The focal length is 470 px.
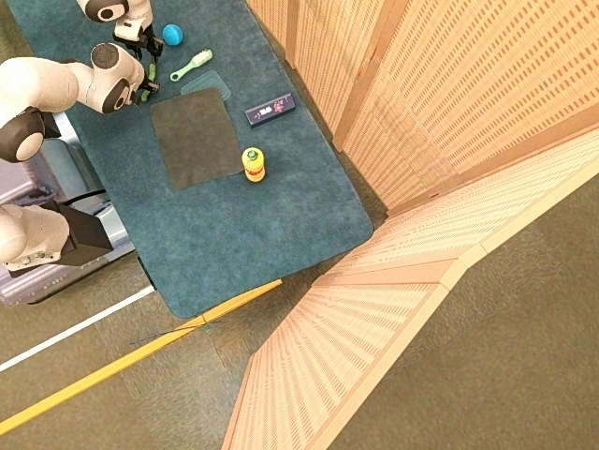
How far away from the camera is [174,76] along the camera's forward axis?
1552mm

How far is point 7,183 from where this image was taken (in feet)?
4.763

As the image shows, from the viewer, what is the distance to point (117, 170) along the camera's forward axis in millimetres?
1505

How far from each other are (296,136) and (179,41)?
49.1 cm

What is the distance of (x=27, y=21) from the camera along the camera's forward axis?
5.075 ft

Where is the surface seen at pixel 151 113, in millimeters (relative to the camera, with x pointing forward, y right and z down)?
(1530, -485, -362)

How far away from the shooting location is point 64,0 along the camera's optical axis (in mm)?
1562

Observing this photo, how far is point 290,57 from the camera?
7.511 feet

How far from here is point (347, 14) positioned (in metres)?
1.455

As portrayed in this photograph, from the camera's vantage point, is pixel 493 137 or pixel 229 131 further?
pixel 229 131

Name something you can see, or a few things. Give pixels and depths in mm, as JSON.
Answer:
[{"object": "dark gray mat", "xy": [195, 138], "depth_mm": 1528}, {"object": "dark blue box", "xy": [282, 106], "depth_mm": 1523}, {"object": "yellow dish soap bottle", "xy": [254, 167], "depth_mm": 1339}, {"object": "clear blue plastic lid", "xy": [202, 83], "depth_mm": 1552}]

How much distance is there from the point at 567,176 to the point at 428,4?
64.1 cm

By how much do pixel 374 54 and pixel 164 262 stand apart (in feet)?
2.988

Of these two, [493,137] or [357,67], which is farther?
[357,67]

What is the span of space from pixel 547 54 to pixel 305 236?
2.861 feet

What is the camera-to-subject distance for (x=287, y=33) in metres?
2.114

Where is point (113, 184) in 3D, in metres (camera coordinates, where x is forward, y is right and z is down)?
(1.499, -0.595, -0.130)

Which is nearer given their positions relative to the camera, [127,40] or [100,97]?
[100,97]
